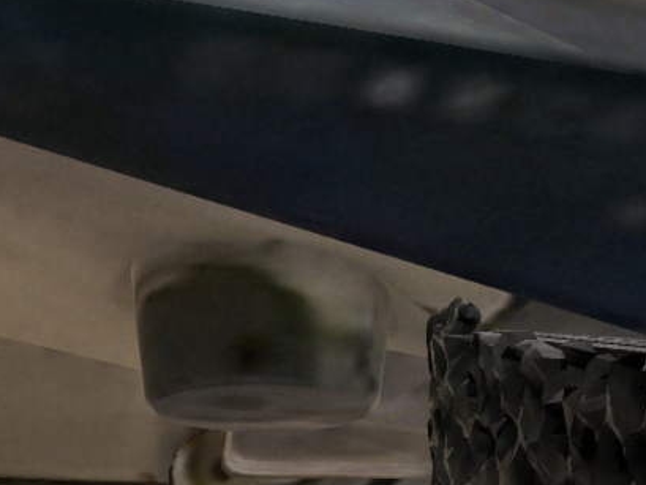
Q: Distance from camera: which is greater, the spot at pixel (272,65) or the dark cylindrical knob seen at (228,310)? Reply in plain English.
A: The dark cylindrical knob seen at (228,310) is the more distant one.
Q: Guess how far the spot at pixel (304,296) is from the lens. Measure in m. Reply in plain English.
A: Roughly 0.235 metres.
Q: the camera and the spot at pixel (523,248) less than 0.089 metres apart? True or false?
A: false
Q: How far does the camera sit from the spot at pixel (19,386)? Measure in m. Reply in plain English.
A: Close to 0.336 metres.
